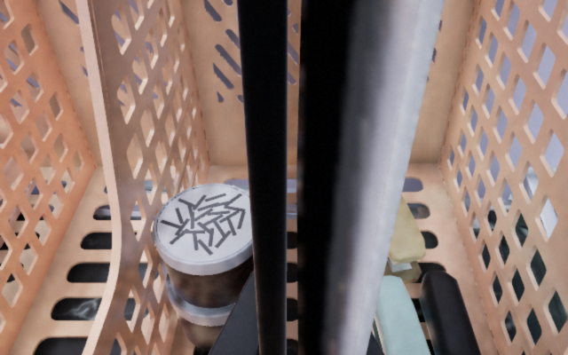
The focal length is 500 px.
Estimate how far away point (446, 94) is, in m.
0.311
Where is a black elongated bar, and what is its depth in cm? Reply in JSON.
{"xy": [436, 300], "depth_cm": 24.1}
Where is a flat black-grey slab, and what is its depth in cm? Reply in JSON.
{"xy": [355, 126], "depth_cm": 4.6}
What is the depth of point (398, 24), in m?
0.028
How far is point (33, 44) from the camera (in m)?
0.295
